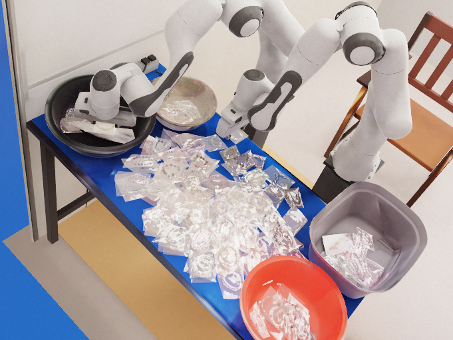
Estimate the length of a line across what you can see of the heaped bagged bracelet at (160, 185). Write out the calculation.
Physical size ≈ 9.7 cm
Edges: (145, 185), (175, 185)
Size in pixels = 175 − 145 = 30 px
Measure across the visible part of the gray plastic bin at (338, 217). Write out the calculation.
Physical size ≈ 31.3 cm
Edges: (328, 202), (403, 277)
Size in pixels = √((403 − 328)² + (277 − 202)²) = 106 px
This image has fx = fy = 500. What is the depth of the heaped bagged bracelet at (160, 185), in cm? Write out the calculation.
Depth = focal length × physical size / size in pixels = 500 × 9.7 / 30 = 161.7 cm
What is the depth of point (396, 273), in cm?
150.5
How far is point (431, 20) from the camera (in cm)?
268.2
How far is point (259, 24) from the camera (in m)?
1.502
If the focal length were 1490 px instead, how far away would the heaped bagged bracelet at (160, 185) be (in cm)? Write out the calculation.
Depth = focal length × physical size / size in pixels = 1490 × 9.7 / 30 = 481.8 cm
